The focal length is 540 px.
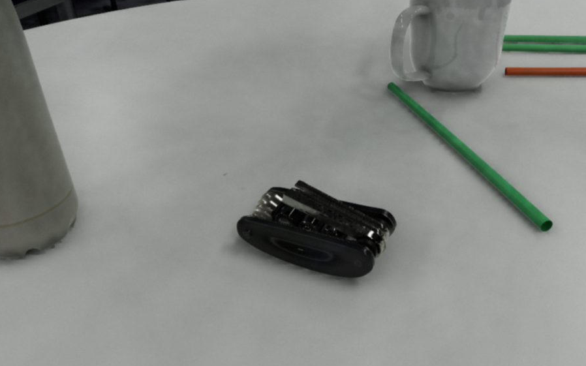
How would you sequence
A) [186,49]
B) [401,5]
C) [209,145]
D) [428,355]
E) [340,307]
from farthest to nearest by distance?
[401,5], [186,49], [209,145], [340,307], [428,355]

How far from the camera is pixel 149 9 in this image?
908 millimetres

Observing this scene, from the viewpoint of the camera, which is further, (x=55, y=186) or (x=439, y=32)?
(x=439, y=32)

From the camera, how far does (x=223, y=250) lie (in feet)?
1.119

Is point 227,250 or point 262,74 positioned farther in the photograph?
point 262,74

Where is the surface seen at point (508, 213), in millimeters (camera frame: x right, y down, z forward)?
(141, 20, 356)

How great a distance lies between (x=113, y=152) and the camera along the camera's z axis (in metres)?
0.466

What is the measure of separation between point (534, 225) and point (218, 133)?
27.0cm

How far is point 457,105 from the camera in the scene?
19.88 inches

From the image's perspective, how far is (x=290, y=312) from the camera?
292 millimetres

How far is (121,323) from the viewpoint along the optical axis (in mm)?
293

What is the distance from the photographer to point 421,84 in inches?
21.81

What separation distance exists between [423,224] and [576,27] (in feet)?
1.582

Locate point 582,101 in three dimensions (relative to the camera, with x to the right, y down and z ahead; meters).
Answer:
(0.264, -0.074, 0.495)

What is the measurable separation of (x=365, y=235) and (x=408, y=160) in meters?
0.139

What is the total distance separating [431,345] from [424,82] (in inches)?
13.36

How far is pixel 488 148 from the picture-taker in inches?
16.99
